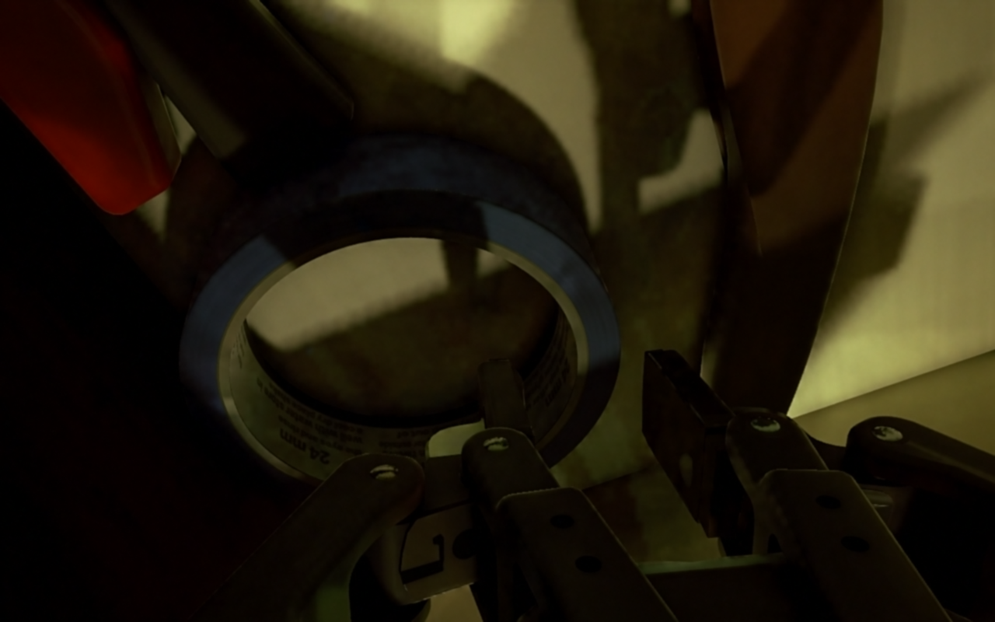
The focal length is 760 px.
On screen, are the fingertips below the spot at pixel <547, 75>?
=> Yes.
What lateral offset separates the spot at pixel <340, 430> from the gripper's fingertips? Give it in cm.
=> Left by 5.6 centimeters.
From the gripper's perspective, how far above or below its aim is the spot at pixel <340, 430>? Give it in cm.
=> Down by 2.1 centimeters.
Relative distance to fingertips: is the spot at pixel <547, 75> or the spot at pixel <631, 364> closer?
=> The spot at pixel <631, 364>.
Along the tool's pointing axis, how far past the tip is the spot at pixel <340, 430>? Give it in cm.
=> 2.8 centimeters.
